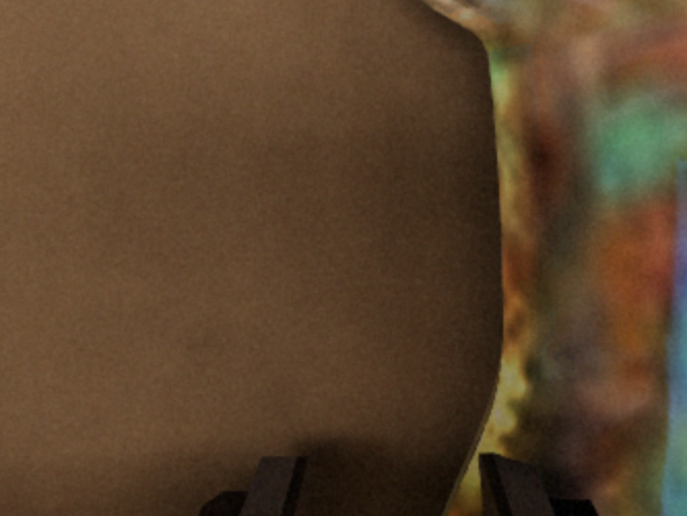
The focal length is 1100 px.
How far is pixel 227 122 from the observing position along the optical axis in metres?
0.16

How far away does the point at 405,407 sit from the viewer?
0.547ft

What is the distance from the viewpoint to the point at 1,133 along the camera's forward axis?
5.99 inches

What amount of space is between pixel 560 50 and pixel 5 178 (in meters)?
0.08

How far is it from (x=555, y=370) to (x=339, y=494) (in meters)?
0.04

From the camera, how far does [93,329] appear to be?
15.9 centimetres

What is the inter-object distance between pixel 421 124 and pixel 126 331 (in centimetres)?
5.2

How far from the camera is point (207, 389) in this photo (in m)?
0.16

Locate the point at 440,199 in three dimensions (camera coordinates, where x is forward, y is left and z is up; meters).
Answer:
(0.162, -0.014, 0.009)

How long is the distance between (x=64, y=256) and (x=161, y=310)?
0.02 m

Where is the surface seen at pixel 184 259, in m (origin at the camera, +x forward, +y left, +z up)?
(0.159, 0.023, 0.000)

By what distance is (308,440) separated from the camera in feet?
0.54

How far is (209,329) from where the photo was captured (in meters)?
0.16

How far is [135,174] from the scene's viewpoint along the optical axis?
0.16 m

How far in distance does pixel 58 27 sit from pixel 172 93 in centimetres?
1.8

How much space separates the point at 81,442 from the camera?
162 mm

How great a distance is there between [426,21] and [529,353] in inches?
1.94

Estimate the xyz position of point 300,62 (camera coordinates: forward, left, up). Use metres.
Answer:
(0.155, 0.006, 0.028)
